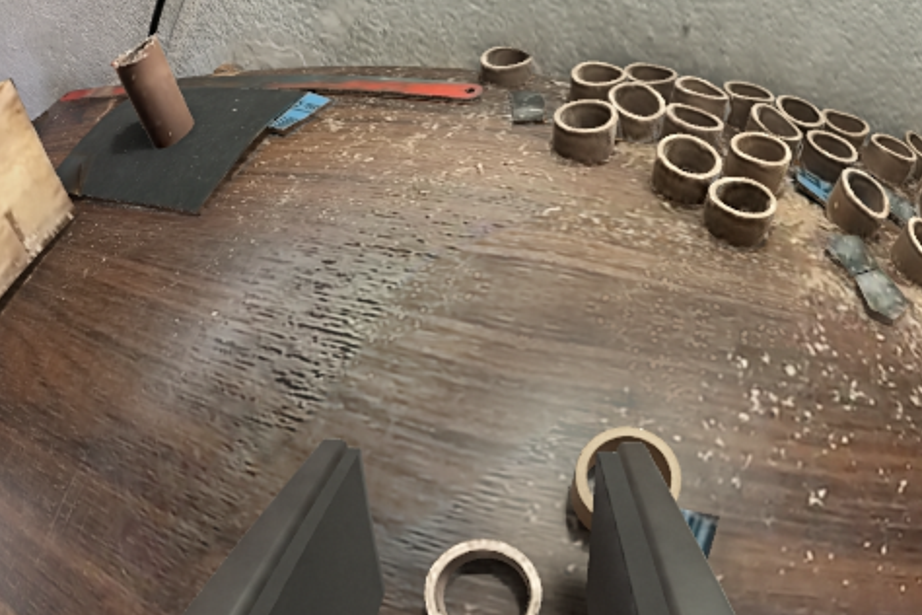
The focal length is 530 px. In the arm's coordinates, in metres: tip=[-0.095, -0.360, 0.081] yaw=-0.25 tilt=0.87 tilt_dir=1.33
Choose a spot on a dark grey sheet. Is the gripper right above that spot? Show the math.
Dark grey sheet: pixel (123, 168)
Where the gripper would land: (489, 547)
Gap right in the picture ≈ -0.163 m
Gap up in the picture ≈ 0.136 m
Picture right, in the arm's axes = (cos(yaw), sin(yaw)) = (cos(-0.25), sin(-0.25)) = (0.969, -0.247)
Picture up, in the arm's axes = (-sin(yaw), cos(yaw)) = (0.247, 0.969)
Move = gap right × picture right + gap up × picture up = -0.163 × (0.969, -0.247) + 0.136 × (0.247, 0.969) = (-0.124, 0.172) m
Target = tip + move = (-0.095, -0.360) + (-0.124, 0.172) = (-0.219, -0.188) m
Length of the move = √((-0.124)² + 0.172²) = 0.212 m
Lined up (within 0.02 m)? 0.212 ≥ 0.02, so no
